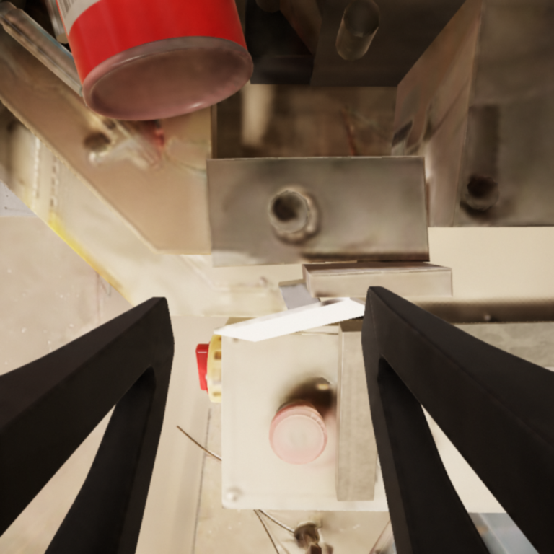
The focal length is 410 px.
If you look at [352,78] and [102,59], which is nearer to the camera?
[102,59]

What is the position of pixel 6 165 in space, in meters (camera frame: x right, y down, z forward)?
(-0.158, -0.065, 0.241)

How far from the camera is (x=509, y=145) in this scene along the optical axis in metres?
0.136

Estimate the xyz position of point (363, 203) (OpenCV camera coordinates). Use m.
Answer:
(0.033, -0.028, 0.156)

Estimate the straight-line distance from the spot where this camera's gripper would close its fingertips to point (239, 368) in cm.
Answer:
19.0

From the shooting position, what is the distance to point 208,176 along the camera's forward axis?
0.155 metres

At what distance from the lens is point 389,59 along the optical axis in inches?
7.72

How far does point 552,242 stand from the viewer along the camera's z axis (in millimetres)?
243

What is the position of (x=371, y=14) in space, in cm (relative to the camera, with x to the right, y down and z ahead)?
(3.0, -8.3, 13.0)

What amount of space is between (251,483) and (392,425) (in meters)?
0.241

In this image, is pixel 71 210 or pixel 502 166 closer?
pixel 502 166

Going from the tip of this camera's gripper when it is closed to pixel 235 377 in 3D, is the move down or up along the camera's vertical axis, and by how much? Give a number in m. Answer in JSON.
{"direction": "down", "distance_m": 0.057}

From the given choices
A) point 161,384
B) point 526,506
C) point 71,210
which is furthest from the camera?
point 71,210

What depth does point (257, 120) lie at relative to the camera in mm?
237

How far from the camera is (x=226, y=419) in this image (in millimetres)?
274

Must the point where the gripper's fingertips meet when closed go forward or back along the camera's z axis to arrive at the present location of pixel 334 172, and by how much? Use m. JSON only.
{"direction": "forward", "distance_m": 0.066}

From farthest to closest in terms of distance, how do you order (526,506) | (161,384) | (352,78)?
(352,78) > (161,384) > (526,506)

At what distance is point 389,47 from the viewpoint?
0.183m

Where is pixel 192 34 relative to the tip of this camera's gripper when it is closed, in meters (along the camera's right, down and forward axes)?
(-0.025, -0.087, 0.045)

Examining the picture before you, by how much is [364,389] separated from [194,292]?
0.379ft

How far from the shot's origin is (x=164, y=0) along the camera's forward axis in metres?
0.129

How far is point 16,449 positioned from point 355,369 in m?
0.212

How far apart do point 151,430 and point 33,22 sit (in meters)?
0.192

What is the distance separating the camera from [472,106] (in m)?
0.135

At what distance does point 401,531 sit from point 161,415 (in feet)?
0.155

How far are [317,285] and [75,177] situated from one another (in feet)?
0.560

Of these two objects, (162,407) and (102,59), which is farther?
(102,59)
